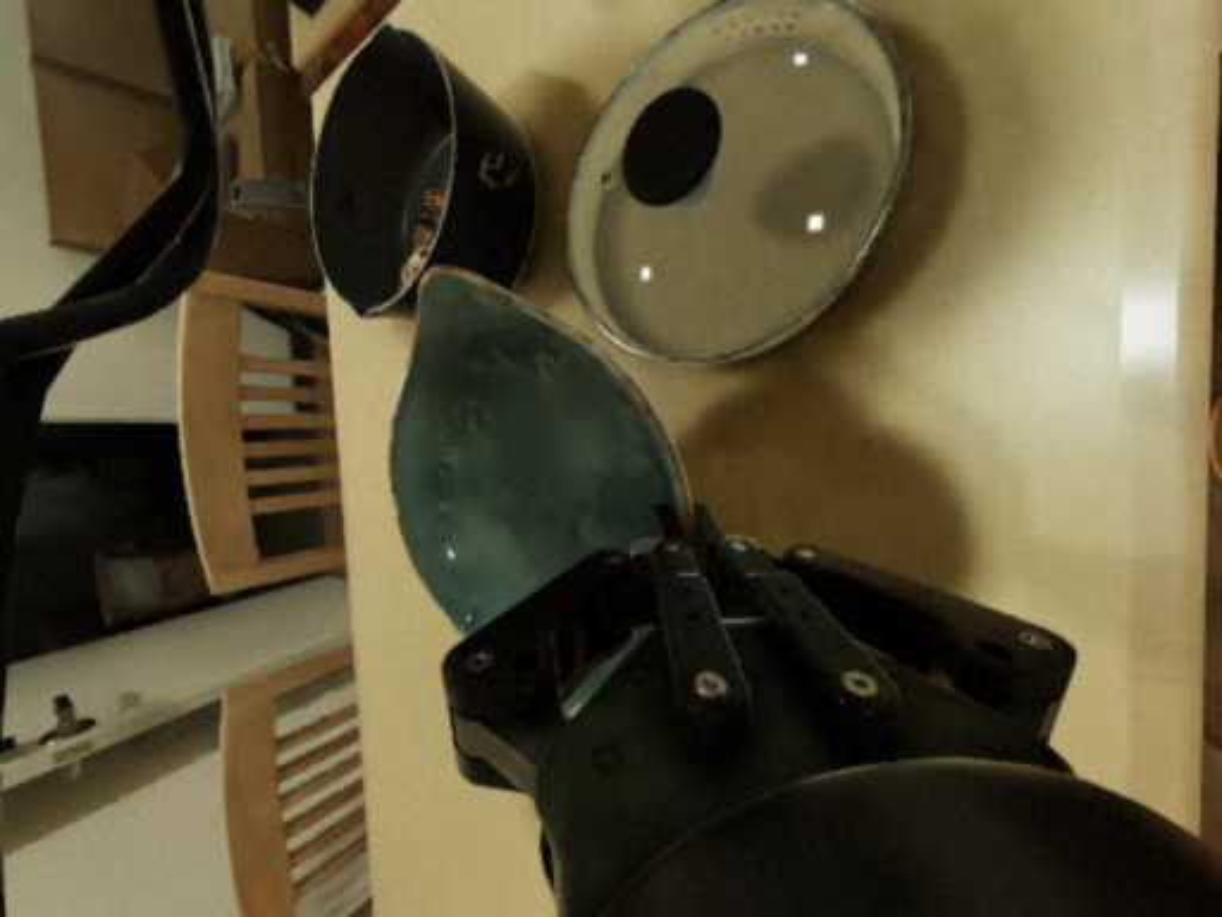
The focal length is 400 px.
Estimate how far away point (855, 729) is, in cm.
6.4
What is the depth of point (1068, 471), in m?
0.193
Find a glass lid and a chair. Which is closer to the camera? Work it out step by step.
Glass lid: at (762, 211), depth ≈ 21.3 cm
Chair: at (215, 469), depth ≈ 61.2 cm
Compare the depths: 21.3 < 61.2
Closer to the camera: glass lid
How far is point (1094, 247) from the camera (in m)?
0.185
